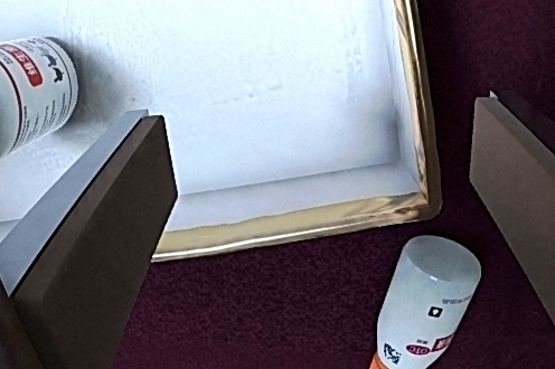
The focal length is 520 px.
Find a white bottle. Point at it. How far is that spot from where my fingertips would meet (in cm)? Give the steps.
Where the fingertips would meet: at (322, 146), depth ≈ 8.3 cm
White bottle: at (447, 265), depth ≈ 16.1 cm
Forward = object depth - fingertip depth = 16.1 - 8.3 = 7.8 cm
Right of the fingertips ≈ 3.8 cm
Down from the fingertips ≈ 3.3 cm
Distance = sqrt(forward^2 + right^2 + down^2) = sqrt(7.8^2 + 3.8^2 + 3.3^2) = 9.3 cm
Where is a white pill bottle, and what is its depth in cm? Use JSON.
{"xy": [38, 90], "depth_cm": 14.0}
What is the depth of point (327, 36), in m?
0.158
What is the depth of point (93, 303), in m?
0.048
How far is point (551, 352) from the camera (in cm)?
20.1
